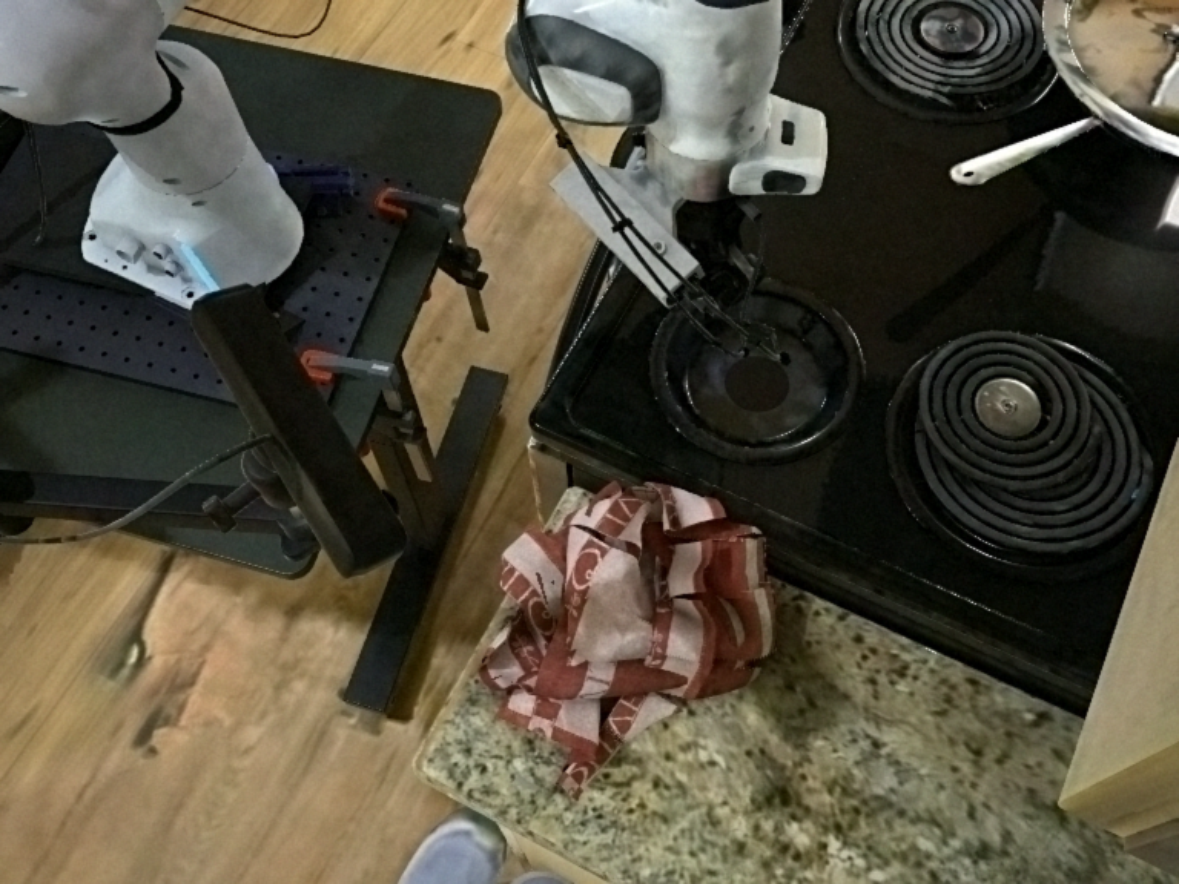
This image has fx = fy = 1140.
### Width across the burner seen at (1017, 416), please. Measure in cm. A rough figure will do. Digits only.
15

